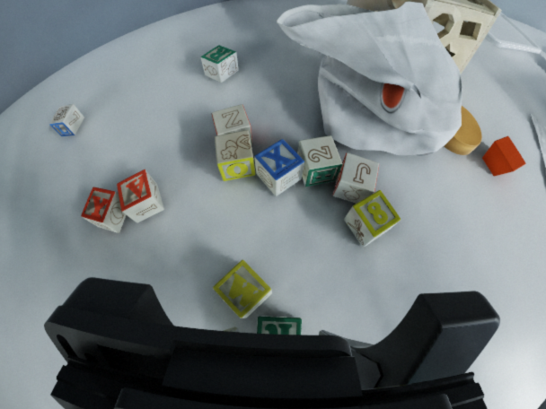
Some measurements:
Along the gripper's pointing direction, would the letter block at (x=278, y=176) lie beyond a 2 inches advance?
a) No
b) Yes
b
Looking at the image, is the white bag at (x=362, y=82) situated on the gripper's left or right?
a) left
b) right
b
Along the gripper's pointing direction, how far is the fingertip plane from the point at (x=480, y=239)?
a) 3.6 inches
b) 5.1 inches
a
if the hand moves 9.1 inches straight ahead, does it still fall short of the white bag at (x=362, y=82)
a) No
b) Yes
a
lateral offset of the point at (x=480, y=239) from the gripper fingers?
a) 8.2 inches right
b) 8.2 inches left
a
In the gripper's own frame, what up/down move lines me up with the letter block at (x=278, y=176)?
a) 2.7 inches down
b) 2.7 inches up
b
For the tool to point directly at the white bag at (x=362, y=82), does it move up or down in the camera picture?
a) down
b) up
b
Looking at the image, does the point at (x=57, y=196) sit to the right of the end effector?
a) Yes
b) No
b
